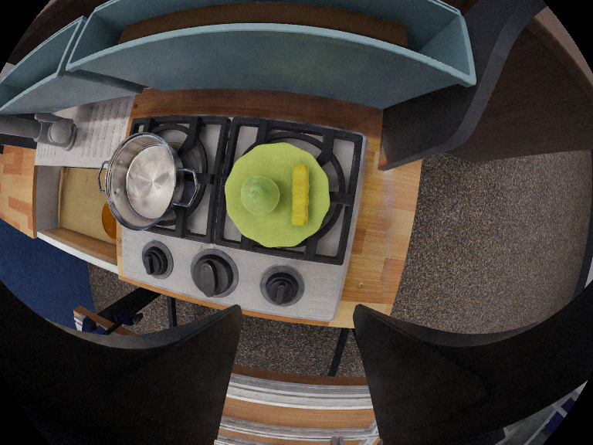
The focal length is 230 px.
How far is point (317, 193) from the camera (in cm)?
20.5
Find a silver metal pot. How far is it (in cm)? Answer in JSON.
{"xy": [152, 170], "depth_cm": 20.9}
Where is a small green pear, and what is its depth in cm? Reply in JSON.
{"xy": [262, 198], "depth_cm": 17.1}
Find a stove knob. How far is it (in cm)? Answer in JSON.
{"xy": [218, 282], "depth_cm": 23.2}
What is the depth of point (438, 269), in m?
0.797
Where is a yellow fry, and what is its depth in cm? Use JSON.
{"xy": [298, 189], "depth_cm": 19.4}
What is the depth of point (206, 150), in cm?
22.7
